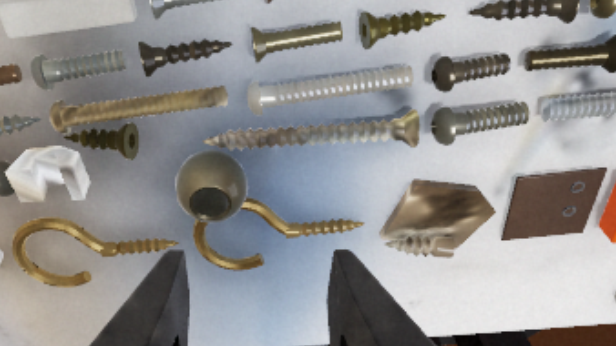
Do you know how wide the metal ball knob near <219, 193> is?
1.7 centimeters wide.

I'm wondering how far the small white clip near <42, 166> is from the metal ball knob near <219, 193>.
I'd say 4.3 centimeters.

